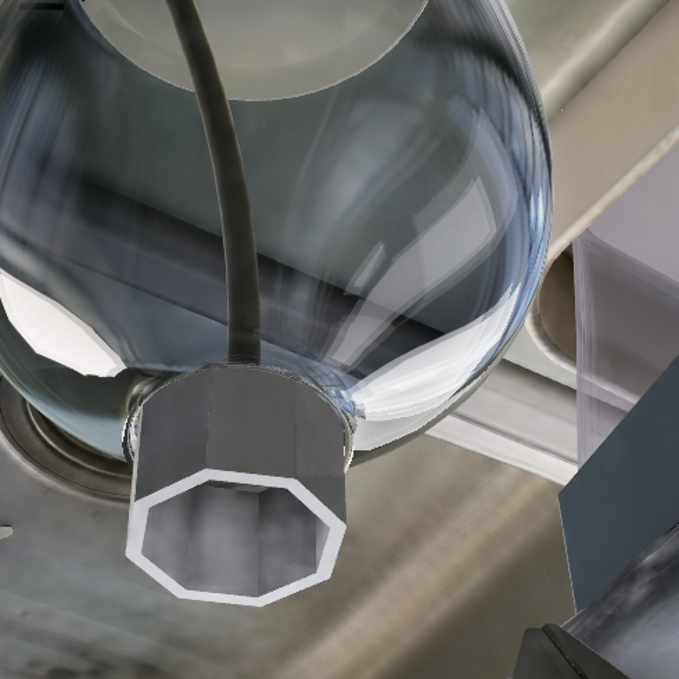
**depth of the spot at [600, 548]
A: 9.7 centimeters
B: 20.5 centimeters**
B

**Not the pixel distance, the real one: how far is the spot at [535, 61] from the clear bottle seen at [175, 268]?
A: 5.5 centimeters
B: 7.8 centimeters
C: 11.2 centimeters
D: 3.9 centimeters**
C

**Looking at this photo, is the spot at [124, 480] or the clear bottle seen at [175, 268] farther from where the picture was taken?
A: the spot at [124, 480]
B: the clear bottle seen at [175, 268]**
A

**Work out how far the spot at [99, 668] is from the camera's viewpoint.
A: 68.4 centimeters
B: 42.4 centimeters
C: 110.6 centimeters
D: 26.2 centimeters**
A

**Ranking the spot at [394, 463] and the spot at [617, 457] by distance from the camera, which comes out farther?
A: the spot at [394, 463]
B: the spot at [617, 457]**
A

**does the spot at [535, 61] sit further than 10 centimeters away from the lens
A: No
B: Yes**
B

